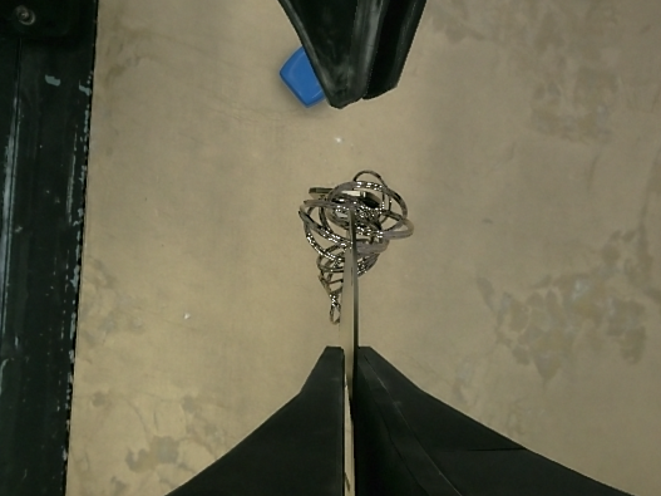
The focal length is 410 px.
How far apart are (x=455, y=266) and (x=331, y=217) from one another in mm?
307

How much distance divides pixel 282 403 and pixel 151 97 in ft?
0.998

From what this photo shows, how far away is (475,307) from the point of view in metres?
0.386

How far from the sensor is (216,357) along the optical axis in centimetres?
37.8

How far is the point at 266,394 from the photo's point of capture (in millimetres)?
381

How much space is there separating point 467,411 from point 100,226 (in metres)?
0.376

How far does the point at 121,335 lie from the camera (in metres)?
0.374

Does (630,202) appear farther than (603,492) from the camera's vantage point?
Yes

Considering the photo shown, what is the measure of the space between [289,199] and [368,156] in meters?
0.083

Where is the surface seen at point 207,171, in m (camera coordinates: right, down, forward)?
(-0.112, -0.070, 0.372)

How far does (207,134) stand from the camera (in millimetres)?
371

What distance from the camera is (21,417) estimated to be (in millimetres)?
369

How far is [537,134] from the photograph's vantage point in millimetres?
383

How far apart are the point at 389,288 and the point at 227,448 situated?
0.681 ft

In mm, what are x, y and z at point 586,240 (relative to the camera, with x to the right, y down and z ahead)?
(241, -7, 388)

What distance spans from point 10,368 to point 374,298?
0.329 meters

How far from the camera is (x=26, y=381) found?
368mm

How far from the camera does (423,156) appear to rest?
379 mm

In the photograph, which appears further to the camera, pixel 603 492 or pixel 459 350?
pixel 459 350

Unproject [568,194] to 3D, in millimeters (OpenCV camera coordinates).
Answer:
(225, -51, 386)

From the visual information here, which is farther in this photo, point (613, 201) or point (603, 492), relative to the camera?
point (613, 201)
